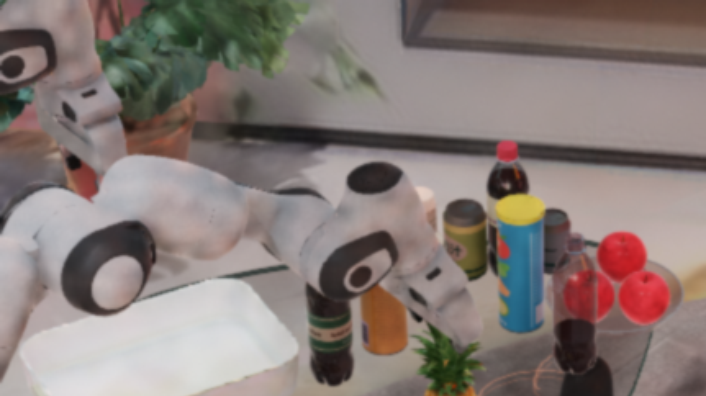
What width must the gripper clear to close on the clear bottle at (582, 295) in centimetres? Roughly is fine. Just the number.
6
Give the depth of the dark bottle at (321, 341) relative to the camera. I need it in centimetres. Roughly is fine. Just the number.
367
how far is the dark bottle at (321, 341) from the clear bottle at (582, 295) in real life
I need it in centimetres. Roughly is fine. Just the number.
37
